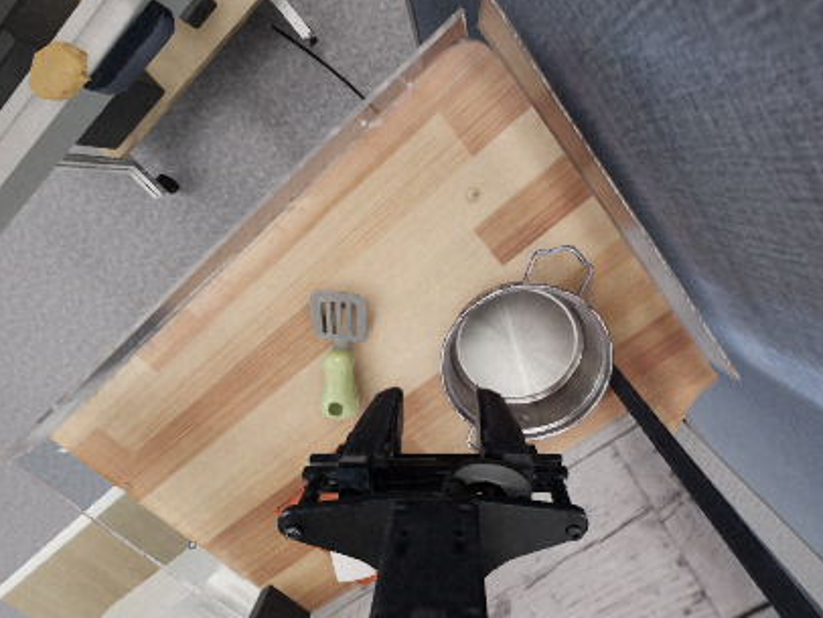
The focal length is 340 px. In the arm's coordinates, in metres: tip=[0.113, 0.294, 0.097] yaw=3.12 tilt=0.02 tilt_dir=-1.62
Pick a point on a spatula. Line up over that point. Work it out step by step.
Spatula: pixel (341, 379)
Where the gripper would land: (441, 378)
Gap right in the image ≈ -0.064 m
Gap up in the image ≈ -0.010 m
Image right, in the arm's axes = (cos(yaw), sin(yaw)) = (cos(3.12), sin(3.12)) = (-1.000, 0.022)
Image up, in the arm's axes = (-sin(yaw), cos(yaw)) = (-0.022, -1.000)
Move = gap right × image right + gap up × image up = -0.064 × (-1.000, 0.022) + (-0.010) × (-0.022, -1.000) = (0.064, 0.009) m
New position = tip + move = (0.113, 0.294) + (0.064, 0.009) = (0.177, 0.303) m
Distance to move = √(0.064² + 0.009²) = 0.065 m
Lined up already (within 0.02 m)? 0.065 ≥ 0.02, so no
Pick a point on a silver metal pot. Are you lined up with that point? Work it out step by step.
Silver metal pot: pixel (540, 349)
Where the gripper would land: (441, 378)
Gap right in the image ≈ 0.064 m
Gap up in the image ≈ 0.003 m
Image right, in the arm's axes = (cos(yaw), sin(yaw)) = (cos(3.12), sin(3.12)) = (-1.000, 0.022)
Image up, in the arm's axes = (-sin(yaw), cos(yaw)) = (-0.022, -1.000)
Move = gap right × image right + gap up × image up = 0.064 × (-1.000, 0.022) + 0.003 × (-0.022, -1.000) = (-0.064, -0.002) m
New position = tip + move = (0.113, 0.294) + (-0.064, -0.002) = (0.049, 0.292) m
Distance to move = √((-0.064)² + (-0.002)²) = 0.064 m
Lined up (within 0.02 m)? 0.064 ≥ 0.02, so no
